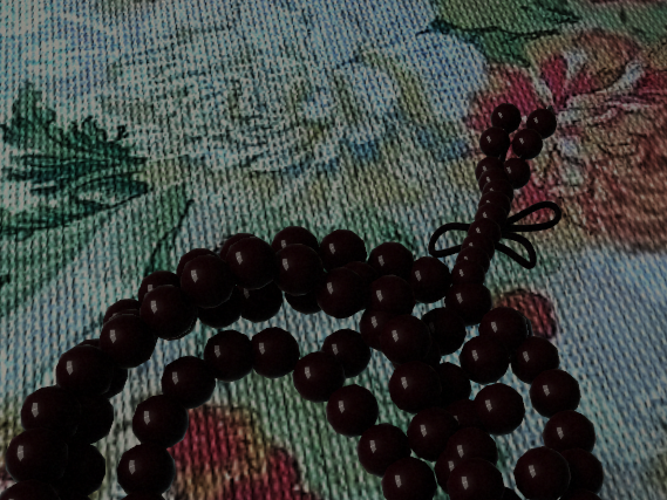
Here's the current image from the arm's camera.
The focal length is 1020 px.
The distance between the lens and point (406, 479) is 10 cm.
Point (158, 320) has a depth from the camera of 11 cm.
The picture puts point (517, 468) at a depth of 10 cm.
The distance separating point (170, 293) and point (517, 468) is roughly 4 cm.
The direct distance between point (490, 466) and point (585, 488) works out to 1 cm.
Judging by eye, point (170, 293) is 11 cm from the camera.
